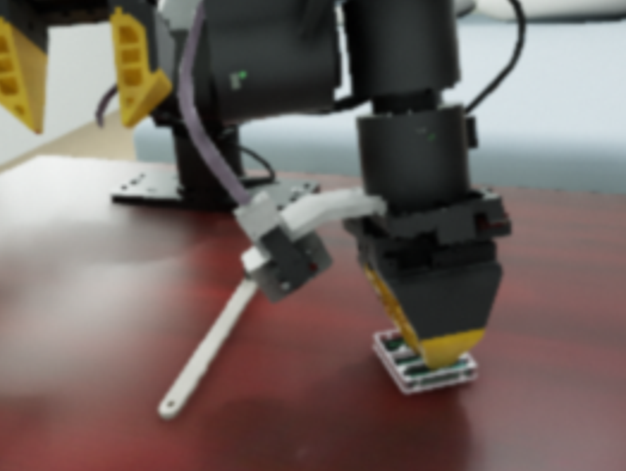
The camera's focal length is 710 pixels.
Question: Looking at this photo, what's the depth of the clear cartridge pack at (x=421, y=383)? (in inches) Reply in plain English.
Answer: In this image, the depth of the clear cartridge pack at (x=421, y=383) is roughly 15.5 inches.

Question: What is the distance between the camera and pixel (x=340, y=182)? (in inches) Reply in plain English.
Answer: The camera sees pixel (x=340, y=182) at a depth of 27.8 inches.

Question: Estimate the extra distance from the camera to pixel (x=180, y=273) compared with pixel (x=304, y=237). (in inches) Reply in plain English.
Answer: The offset in depth of pixel (x=180, y=273) relative to pixel (x=304, y=237) is 6.8 inches.

